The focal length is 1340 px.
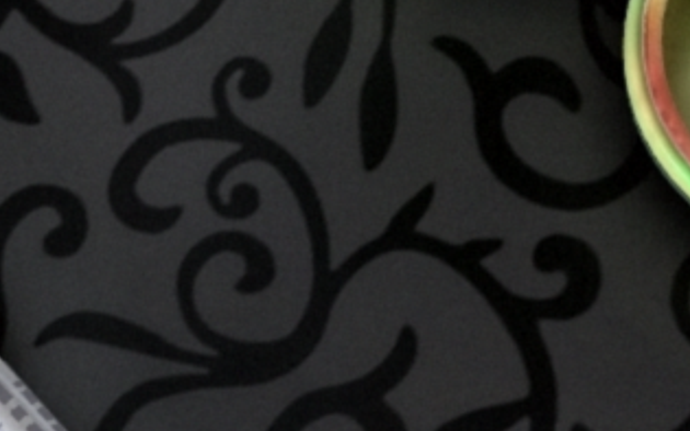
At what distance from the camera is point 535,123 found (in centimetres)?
26.8

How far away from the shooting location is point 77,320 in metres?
0.265

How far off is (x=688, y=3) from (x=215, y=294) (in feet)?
0.363

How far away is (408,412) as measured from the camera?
0.848ft

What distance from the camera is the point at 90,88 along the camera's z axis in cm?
27.3

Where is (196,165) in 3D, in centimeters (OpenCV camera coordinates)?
(-2.9, -1.0, 26.9)

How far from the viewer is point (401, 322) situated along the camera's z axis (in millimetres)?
262

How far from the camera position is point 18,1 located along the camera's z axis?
27.7 cm

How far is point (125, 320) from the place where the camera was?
26.4 centimetres

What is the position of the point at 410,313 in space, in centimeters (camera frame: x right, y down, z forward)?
(1.3, 1.9, 26.2)

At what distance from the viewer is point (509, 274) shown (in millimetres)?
263

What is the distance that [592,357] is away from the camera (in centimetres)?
25.9

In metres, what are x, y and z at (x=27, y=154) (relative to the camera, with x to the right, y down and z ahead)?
(-0.062, -0.012, 0.271)
